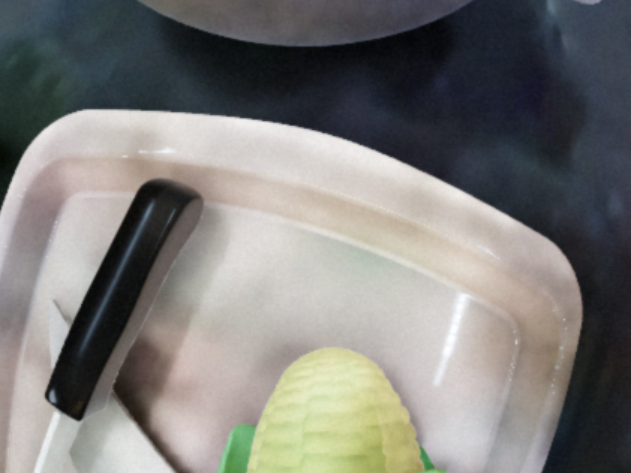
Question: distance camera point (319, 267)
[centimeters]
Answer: 9.2 cm

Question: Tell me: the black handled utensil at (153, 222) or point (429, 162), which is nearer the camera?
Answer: the black handled utensil at (153, 222)

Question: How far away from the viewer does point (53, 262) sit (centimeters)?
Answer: 8.8 cm

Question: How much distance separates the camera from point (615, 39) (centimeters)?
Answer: 11.8 cm

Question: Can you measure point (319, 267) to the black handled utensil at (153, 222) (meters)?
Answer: 0.039 m

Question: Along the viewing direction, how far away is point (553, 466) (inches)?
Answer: 3.5 in

